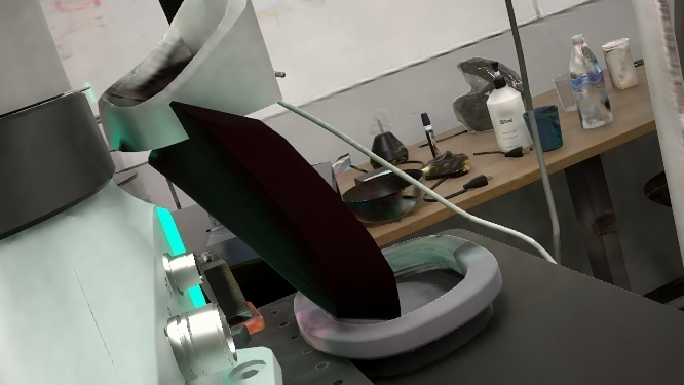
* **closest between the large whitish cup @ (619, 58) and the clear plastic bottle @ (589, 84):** The clear plastic bottle
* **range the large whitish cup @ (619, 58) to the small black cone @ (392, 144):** 1.9 ft
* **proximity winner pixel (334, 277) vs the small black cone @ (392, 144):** Pixel (334, 277)
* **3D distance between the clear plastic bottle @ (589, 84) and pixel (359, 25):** 2.1 ft
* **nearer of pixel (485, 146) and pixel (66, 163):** Pixel (66, 163)
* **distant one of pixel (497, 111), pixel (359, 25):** Pixel (359, 25)
